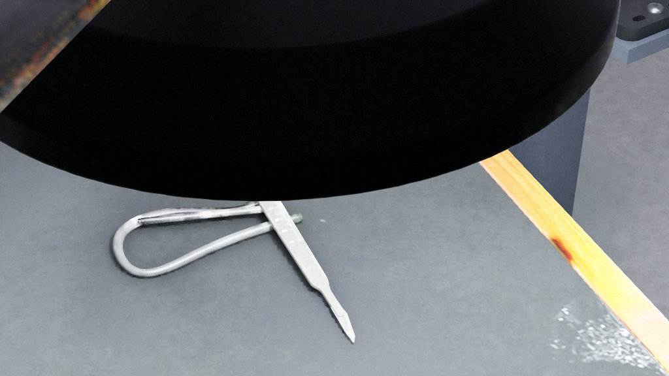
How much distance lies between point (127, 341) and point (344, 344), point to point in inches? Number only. 4.3
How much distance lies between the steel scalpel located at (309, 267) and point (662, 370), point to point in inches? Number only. 7.3
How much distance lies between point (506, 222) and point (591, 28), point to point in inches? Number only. 12.6
